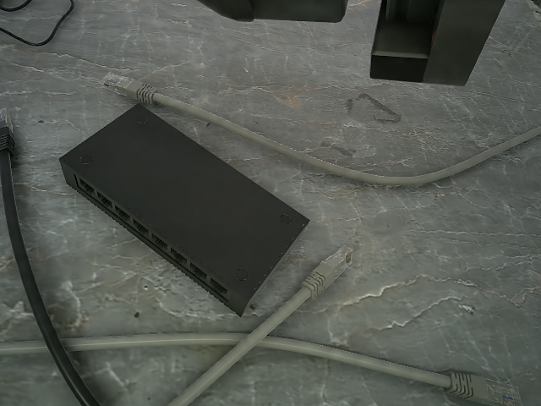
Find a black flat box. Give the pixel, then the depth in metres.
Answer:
(232,237), 0.237 metres

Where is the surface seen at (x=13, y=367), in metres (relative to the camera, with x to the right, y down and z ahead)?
(-0.127, 0.081, 0.200)

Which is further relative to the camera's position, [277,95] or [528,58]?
[528,58]

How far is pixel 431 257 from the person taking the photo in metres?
0.293

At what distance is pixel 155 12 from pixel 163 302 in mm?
277

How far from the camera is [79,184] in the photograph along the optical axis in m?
0.252

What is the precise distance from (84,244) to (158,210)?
0.051 meters

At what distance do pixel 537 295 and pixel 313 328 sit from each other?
0.166 meters

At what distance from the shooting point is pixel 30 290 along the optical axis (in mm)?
205

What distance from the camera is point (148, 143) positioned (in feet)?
0.856

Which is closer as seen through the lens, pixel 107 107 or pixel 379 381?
pixel 379 381

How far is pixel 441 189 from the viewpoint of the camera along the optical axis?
0.332 m

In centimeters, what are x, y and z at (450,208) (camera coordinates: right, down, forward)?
(13.7, 0.4, 32.3)

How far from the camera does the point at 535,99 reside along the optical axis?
1.414 ft

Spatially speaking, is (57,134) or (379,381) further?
(57,134)

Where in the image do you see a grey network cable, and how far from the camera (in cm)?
(128,90), 30.6 cm

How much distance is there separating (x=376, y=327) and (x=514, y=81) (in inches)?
13.07

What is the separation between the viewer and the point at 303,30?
0.412 m

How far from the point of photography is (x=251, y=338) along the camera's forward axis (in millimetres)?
221
